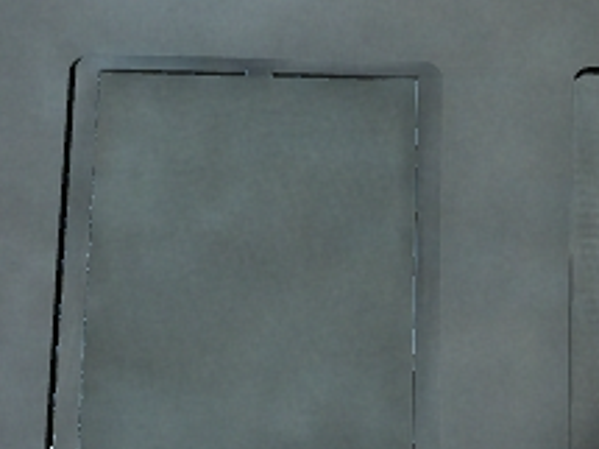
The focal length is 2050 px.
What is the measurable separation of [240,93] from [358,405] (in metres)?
0.03

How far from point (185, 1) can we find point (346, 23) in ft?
0.05

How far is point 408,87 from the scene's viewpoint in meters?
0.18

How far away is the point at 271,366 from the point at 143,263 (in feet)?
0.05

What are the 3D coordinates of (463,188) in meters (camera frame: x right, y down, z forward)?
(0.015, -0.003, 0.182)

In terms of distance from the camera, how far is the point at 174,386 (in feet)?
0.58

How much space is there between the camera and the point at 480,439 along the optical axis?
6.95 inches

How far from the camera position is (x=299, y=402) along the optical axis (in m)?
0.18

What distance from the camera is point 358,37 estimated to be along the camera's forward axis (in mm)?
185

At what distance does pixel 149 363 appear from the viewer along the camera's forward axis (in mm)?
178

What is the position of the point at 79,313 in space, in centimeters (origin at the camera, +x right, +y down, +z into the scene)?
(-1.9, 0.8, 18.0)

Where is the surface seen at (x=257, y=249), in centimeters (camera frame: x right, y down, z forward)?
(-0.4, 0.2, 18.0)

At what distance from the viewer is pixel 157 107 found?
7.19 inches

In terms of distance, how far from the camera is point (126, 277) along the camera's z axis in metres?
0.18

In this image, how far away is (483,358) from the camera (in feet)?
0.58
